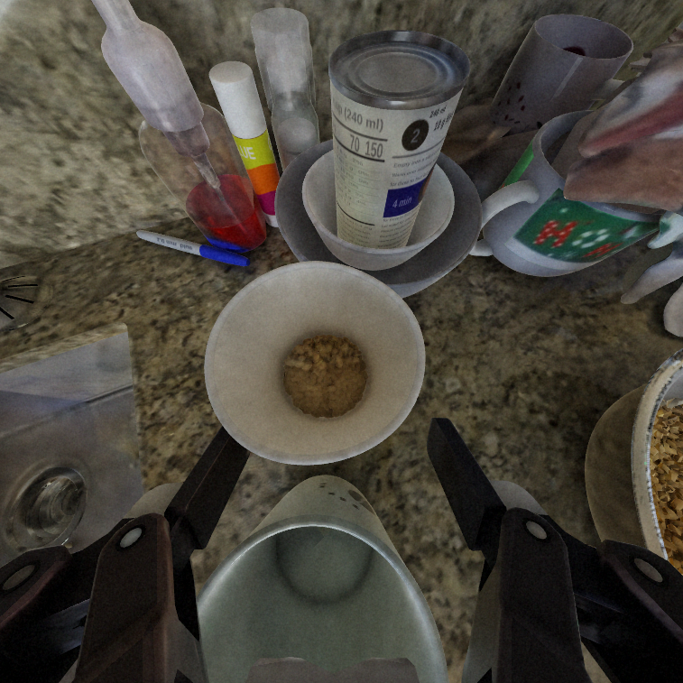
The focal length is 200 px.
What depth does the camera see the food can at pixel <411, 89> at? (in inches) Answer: Roughly 4.1 in.
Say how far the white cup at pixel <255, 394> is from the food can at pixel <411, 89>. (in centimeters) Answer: The distance is about 18.0 cm.
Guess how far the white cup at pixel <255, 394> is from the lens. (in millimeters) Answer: 109 mm, roughly.
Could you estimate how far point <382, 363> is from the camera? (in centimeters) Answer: Roughly 13.1 cm from the viewpoint.
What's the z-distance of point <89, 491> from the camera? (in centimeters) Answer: 30.6 cm, roughly.
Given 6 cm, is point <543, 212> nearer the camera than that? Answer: no
